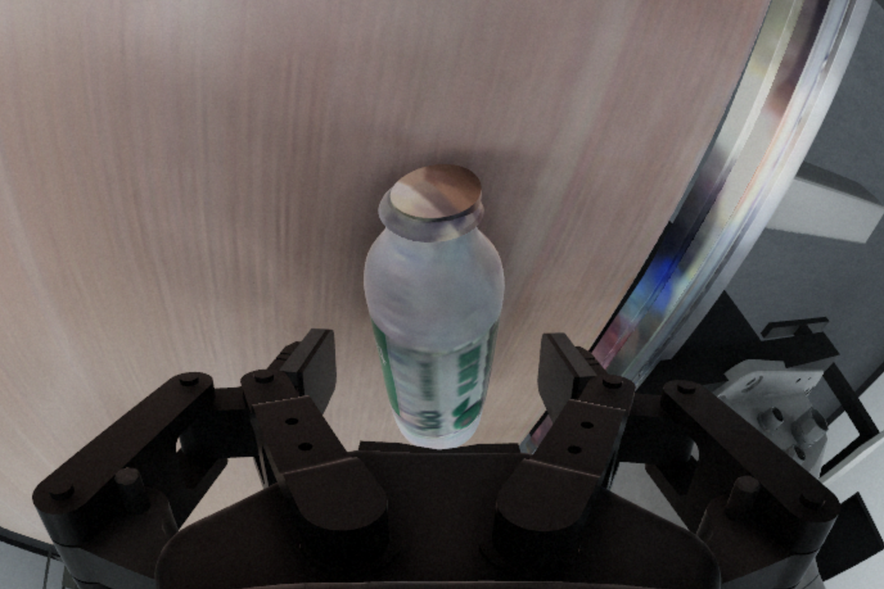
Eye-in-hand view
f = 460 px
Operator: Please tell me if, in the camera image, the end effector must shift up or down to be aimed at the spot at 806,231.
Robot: up
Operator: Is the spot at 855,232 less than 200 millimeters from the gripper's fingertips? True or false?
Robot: false
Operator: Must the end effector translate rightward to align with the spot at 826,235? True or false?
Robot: true
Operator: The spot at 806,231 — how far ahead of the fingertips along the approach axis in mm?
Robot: 41
